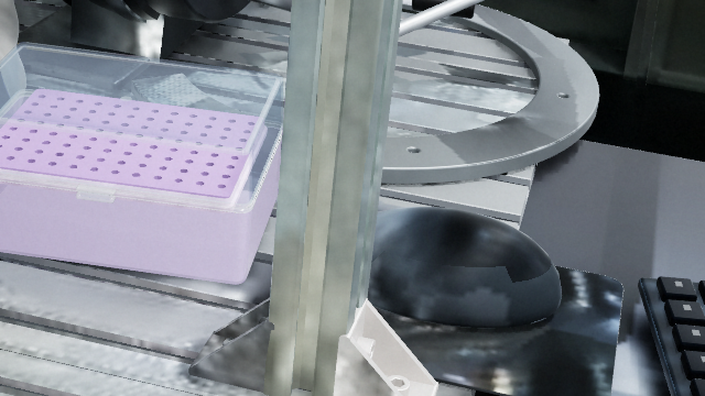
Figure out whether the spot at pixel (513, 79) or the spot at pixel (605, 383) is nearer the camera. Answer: spot at pixel (605, 383)
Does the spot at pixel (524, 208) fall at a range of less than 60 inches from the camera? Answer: Yes.
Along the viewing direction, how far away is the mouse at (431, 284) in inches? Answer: 19.3
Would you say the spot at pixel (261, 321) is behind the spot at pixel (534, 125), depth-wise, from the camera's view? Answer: No.
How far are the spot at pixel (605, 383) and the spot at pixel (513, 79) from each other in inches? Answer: 12.0
